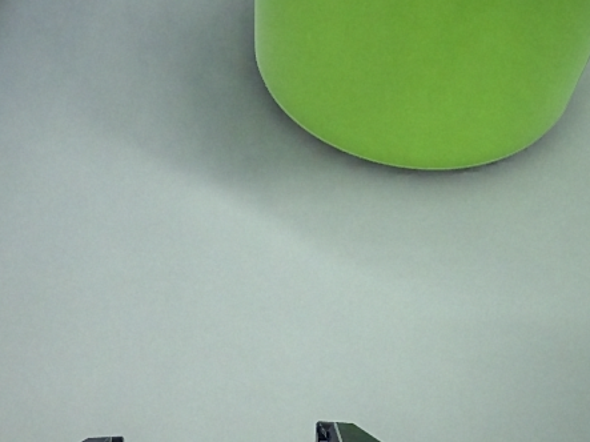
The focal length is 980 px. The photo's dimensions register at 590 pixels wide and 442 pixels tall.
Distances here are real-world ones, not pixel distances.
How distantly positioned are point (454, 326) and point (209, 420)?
6.3cm

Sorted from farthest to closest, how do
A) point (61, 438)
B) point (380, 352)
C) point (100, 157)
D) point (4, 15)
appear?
point (4, 15), point (100, 157), point (380, 352), point (61, 438)

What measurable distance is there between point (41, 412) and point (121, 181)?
0.069 m

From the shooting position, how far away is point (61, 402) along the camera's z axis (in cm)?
21.4

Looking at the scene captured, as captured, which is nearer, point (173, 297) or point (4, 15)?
point (173, 297)

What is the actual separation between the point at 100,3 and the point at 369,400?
0.508ft

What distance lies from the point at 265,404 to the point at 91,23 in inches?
5.45

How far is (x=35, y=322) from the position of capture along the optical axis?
22.6cm

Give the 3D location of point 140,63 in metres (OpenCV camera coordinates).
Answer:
(-0.045, -0.047, 0.285)

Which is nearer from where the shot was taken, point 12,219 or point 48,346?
point 48,346

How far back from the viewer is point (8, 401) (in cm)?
21.3

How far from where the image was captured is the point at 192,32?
0.295 meters

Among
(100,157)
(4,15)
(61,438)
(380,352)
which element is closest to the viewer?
(61,438)

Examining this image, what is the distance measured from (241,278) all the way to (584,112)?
11.5 cm

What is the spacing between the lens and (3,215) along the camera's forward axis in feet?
0.806

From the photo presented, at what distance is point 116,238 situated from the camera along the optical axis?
9.59 inches

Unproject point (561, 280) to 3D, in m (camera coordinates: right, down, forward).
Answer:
(0.065, 0.015, 0.246)

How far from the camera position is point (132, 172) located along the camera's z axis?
25.8 cm

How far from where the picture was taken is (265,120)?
273 millimetres

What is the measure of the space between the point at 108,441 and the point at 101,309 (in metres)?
0.145

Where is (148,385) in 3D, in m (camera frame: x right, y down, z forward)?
(-0.033, 0.037, 0.219)

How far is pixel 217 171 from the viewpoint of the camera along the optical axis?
10.25 inches

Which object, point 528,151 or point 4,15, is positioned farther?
point 4,15
